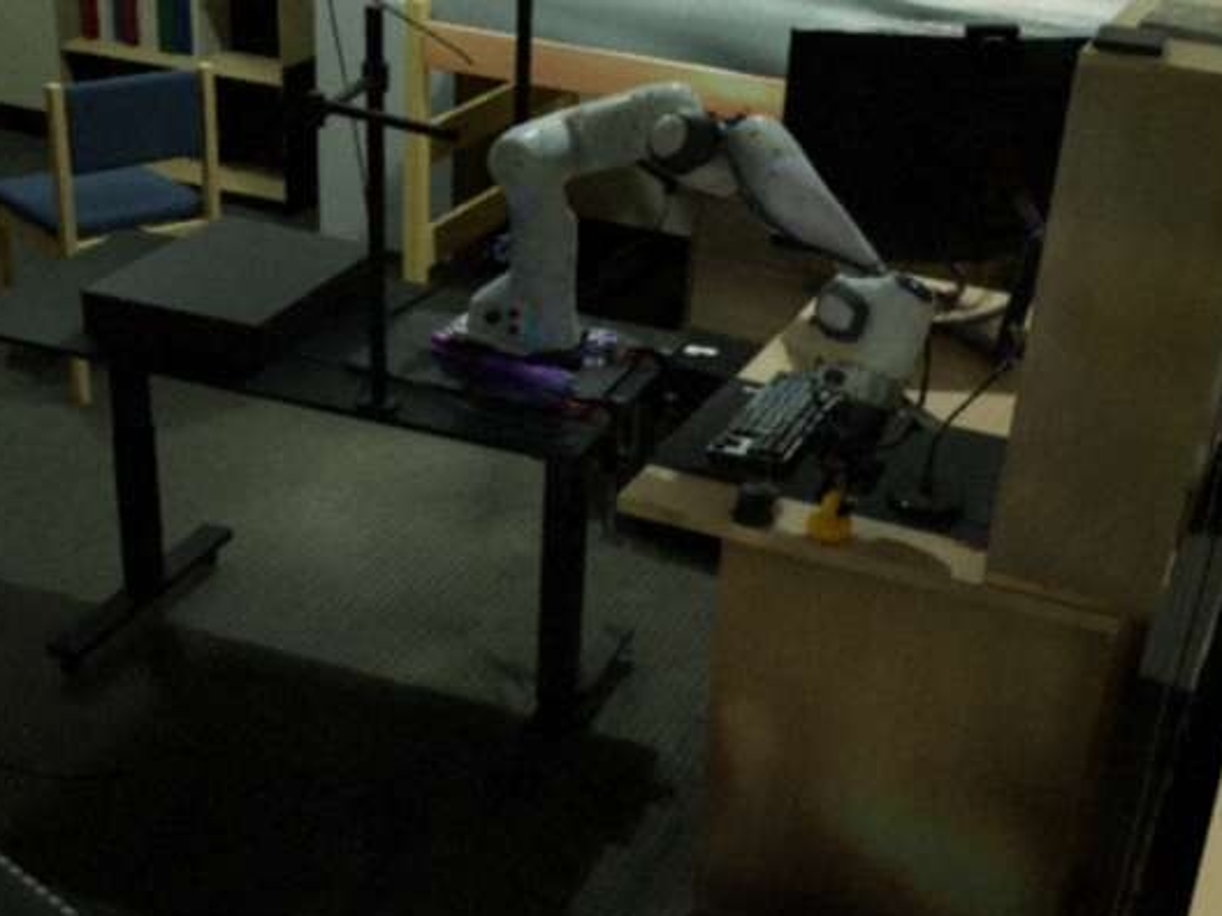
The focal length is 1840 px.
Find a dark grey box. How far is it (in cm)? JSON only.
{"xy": [235, 311], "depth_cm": 321.8}
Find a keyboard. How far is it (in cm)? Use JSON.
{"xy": [789, 395], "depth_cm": 311.8}
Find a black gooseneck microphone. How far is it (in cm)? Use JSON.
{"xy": [924, 492], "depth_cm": 283.3}
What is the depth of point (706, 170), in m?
2.84
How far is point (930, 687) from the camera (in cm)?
278.1
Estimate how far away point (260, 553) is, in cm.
415.2
